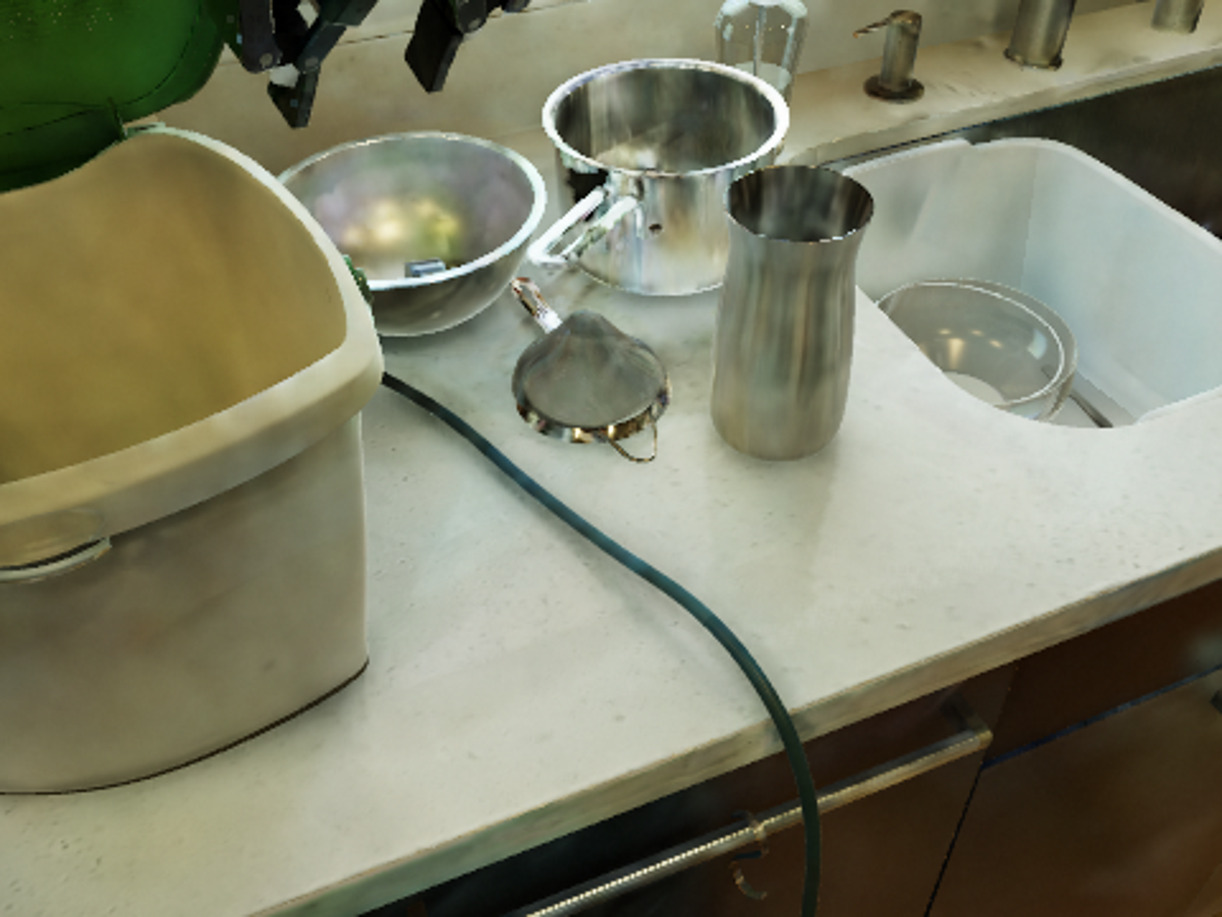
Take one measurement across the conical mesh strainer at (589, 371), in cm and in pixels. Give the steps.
True span ~ 10.1 cm
Opposite edges: (522, 353), (671, 395)
Span in pixels = sqrt((671 - 522)**2 + (395 - 353)**2) = 155 px
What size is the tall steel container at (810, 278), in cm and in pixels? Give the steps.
True span ~ 17.3 cm
Opposite edges: (777, 460), (801, 165)
Span in pixels = sqrt((801 - 777)**2 + (460 - 165)**2) = 296 px
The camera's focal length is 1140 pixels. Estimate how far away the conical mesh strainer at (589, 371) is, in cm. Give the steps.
Depth = focal length * true span / span in pixels = 1140 * 10.1 / 155 = 74.3 cm
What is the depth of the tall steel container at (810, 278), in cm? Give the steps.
Depth = focal length * true span / span in pixels = 1140 * 17.3 / 296 = 66.6 cm
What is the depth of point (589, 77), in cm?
84.9
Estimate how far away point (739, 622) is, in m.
0.61
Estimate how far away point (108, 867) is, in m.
0.52
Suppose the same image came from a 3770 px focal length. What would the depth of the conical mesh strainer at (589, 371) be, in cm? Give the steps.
Depth = focal length * true span / span in pixels = 3770 * 10.1 / 155 = 245.7 cm
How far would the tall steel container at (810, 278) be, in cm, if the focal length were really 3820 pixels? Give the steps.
Depth = focal length * true span / span in pixels = 3820 * 17.3 / 296 = 223.3 cm
